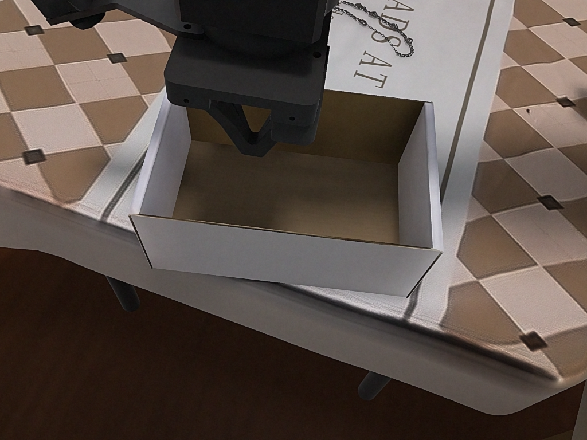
**Question:** How far does the thin silver chain bracelet at x=357, y=4 lie from the point of view of this shot, in inches?
**Answer:** around 20.5 inches

**Question:** How far from the camera would you say the spot at x=273, y=136 is, in inches?
**Answer:** around 9.2 inches

**Question:** Work out whether the spot at x=121, y=301 or the spot at x=424, y=117 is the more distant one.
**Answer:** the spot at x=121, y=301

**Question:** What distance separates the spot at x=292, y=32 from the camera, in inches?
**Answer:** around 7.8 inches

